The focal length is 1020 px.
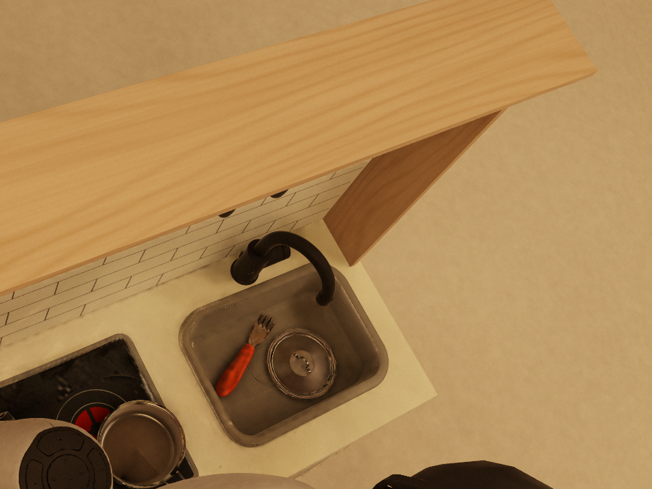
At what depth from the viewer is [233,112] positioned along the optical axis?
75.9 cm

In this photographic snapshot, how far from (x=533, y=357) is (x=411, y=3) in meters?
0.941

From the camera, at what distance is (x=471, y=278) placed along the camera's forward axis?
2.263 meters

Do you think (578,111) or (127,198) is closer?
(127,198)

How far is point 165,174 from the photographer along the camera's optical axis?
2.351 ft

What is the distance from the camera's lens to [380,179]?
122.3 centimetres

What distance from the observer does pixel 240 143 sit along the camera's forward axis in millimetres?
751

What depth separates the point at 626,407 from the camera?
2.270 m

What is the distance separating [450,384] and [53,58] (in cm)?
106.8

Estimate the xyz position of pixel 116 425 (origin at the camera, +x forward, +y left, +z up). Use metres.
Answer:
(1.141, 0.235, -0.203)

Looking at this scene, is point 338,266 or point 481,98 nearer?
point 481,98

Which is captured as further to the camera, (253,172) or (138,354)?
(138,354)

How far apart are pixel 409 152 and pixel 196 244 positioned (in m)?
0.265

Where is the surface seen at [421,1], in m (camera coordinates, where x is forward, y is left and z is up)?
(2.564, -0.239, 0.611)

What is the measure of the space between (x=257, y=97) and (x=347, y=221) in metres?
0.552

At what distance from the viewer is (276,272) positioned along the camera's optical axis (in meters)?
1.304

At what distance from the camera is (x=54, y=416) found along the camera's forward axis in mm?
1121
